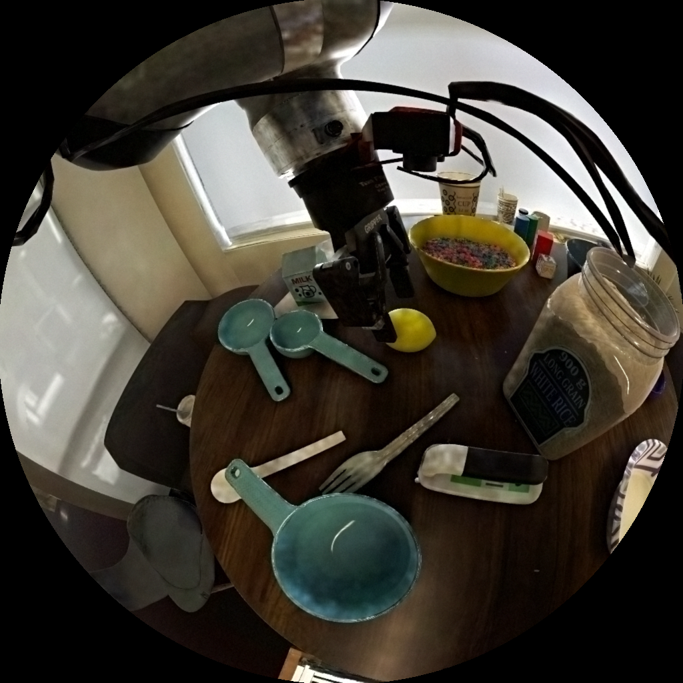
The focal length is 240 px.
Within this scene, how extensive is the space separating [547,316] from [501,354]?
0.120 m

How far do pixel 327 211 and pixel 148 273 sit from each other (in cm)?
141.1

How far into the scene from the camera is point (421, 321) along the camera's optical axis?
22.2cm

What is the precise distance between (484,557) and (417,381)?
0.183 m

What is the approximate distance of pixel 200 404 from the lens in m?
0.265

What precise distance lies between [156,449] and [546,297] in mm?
1361

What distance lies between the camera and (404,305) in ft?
0.994

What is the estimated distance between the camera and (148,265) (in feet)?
3.237

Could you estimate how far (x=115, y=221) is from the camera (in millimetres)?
714

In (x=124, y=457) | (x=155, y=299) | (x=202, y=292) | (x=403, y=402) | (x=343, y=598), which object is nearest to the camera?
(x=343, y=598)

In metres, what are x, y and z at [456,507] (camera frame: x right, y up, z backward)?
(0.093, -0.134, -0.143)

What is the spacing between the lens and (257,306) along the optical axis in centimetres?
31.6

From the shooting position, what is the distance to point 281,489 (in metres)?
0.183

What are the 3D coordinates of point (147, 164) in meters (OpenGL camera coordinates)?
(-1.065, 0.970, -0.713)

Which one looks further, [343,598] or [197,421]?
[197,421]

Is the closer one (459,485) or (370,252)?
(459,485)

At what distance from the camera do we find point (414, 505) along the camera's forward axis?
15.3cm
